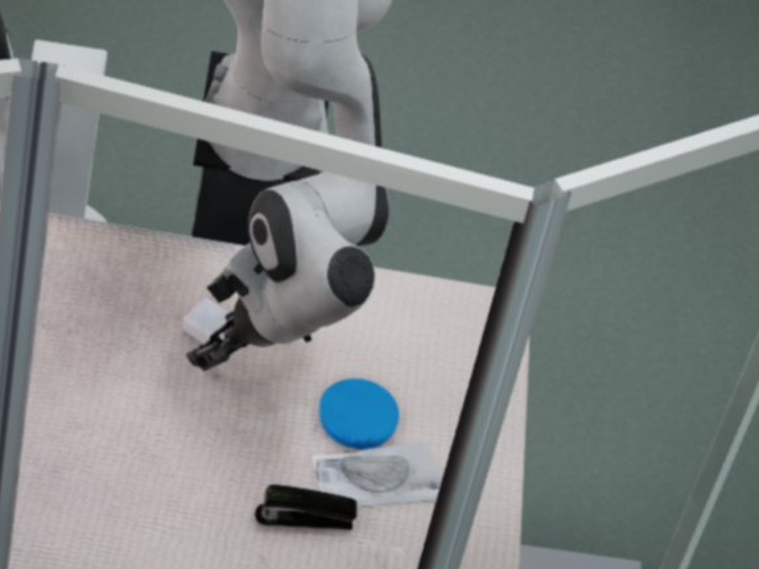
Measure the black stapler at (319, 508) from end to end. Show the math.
Real size ~ 12.0 cm
Opposite edges: (262, 504), (357, 511)
Size in the image = sqrt((357 - 262)**2 + (511 - 504)**2) = 95 px
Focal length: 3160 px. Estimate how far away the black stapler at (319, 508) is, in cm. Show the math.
Distance from the camera = focal length * real size / size in the image = 3160 * 12.0 / 95 = 399.2 cm
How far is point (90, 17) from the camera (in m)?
5.40
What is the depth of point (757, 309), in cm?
523.7
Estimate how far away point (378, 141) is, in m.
3.81
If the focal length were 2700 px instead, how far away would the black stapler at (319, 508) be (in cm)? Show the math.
Distance from the camera = focal length * real size / size in the image = 2700 * 12.0 / 95 = 341.1 cm
